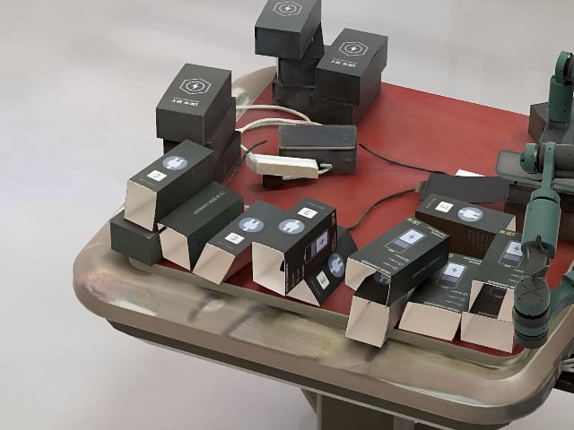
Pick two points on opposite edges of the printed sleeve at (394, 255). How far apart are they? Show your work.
True size ≈ 11.6 cm
Endpoints: (380, 235), (416, 285)
Apparent size = sqrt((416 - 380)^2 + (285 - 235)^2) = 62 px
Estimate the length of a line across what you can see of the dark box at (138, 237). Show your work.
True size ≈ 10.9 cm
Endpoints: (110, 226), (161, 247)
Apparent size = sqrt((161 - 110)^2 + (247 - 226)^2) = 55 px
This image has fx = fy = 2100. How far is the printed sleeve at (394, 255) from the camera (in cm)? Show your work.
Depth = focal length * true size / apparent size = 2100 * 11.6 / 62 = 392.9 cm
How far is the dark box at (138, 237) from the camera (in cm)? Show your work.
Depth = focal length * true size / apparent size = 2100 * 10.9 / 55 = 416.2 cm
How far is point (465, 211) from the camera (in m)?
4.094
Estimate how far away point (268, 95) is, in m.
4.638
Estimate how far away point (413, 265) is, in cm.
385.2
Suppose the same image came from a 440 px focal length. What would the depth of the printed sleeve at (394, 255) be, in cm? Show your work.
Depth = focal length * true size / apparent size = 440 * 11.6 / 62 = 82.3 cm
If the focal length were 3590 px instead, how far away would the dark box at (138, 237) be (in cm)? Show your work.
Depth = focal length * true size / apparent size = 3590 * 10.9 / 55 = 711.5 cm
